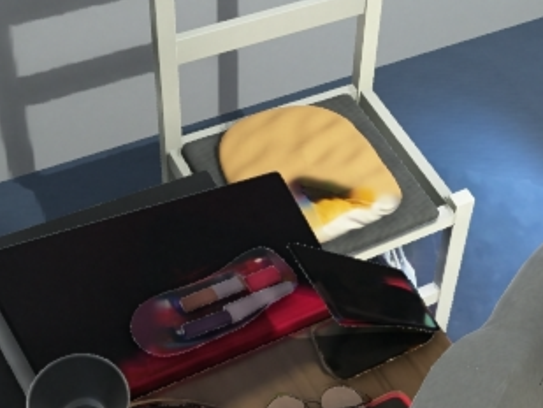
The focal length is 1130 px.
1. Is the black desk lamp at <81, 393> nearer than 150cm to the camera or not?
Yes.
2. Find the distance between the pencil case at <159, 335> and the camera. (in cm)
153
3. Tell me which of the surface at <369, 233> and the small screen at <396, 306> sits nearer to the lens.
small screen at <396, 306>
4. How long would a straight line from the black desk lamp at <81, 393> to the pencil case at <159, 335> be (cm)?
43
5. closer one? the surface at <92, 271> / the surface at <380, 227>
surface at <92, 271>
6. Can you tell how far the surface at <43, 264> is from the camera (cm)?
162
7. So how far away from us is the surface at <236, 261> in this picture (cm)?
161
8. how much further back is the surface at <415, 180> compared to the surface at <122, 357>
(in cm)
69
